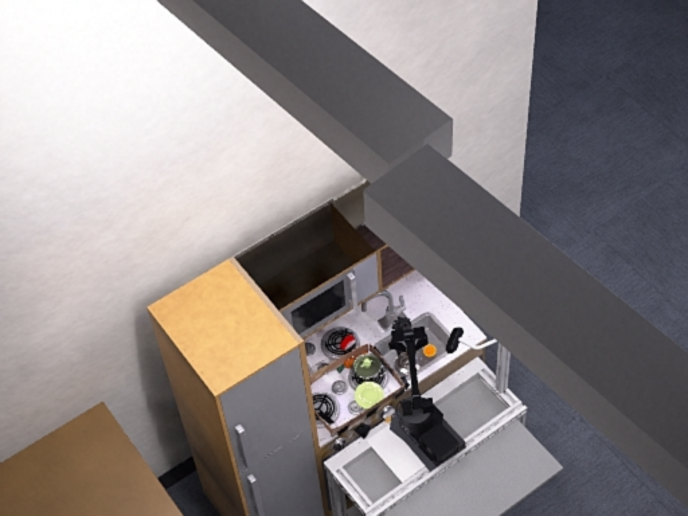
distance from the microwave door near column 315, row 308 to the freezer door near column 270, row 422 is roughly 1.2 ft
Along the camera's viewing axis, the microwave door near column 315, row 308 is 12.9 ft out.
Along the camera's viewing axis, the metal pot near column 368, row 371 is 14.4 ft out.
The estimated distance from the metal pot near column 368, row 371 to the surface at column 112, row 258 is 3.3 ft.
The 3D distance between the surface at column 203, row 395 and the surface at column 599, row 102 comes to 8.8 ft.
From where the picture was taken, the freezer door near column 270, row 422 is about 13.0 ft away.
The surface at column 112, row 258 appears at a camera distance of 12.3 ft.
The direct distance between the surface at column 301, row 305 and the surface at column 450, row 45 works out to 3.0 ft.
